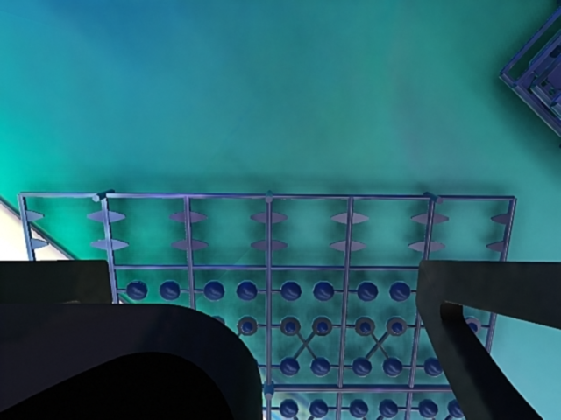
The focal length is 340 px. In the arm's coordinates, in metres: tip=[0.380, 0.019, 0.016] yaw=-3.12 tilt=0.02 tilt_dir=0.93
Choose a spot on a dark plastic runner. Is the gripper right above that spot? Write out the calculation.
Dark plastic runner: at (555, 122)
Spot straight below the gripper: (269, 242)
Error right in the image: about 0.094 m
Error up in the image: about 0.045 m
Image right, in the arm's axes = (cos(yaw), sin(yaw)) = (cos(-3.12), sin(-3.12)) = (-1.000, -0.022)
Image up, in the arm's axes = (-sin(yaw), cos(yaw)) = (0.022, -1.000)
Move = error right * image right + error up * image up = 0.094 * (-1.000, -0.022) + 0.045 * (0.022, -1.000) = (-0.093, -0.047) m
New position = tip + move = (0.380, 0.019) + (-0.093, -0.047) = (0.287, -0.028) m
Length of the move = sqrt((-0.093)^2 + (-0.047)^2) = 0.104 m
Lined up (within 0.02 m)? 0.104 >= 0.02, so no
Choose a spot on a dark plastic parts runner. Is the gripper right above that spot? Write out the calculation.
Dark plastic parts runner: at (137, 290)
Spot straight below the gripper: (269, 242)
Error right in the image: about -0.052 m
Error up in the image: about -0.019 m
Image right, in the arm's axes = (cos(yaw), sin(yaw)) = (cos(-3.12), sin(-3.12)) = (-1.000, -0.022)
Image up, in the arm's axes = (-sin(yaw), cos(yaw)) = (0.022, -1.000)
Move = error right * image right + error up * image up = -0.052 * (-1.000, -0.022) + (-0.019) * (0.022, -1.000) = (0.052, 0.020) m
New position = tip + move = (0.380, 0.019) + (0.052, 0.020) = (0.432, 0.039) m
Length of the move = sqrt(0.052^2 + 0.020^2) = 0.056 m
Lined up (within 0.02 m)? 0.056 >= 0.02, so no
